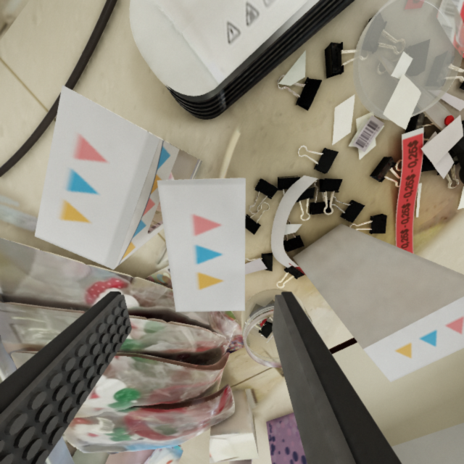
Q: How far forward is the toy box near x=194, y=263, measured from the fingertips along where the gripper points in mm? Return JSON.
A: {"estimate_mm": 16}
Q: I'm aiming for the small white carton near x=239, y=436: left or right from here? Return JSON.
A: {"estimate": "right"}
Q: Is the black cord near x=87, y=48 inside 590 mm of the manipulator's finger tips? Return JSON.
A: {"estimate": true}
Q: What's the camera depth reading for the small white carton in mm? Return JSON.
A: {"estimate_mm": 284}
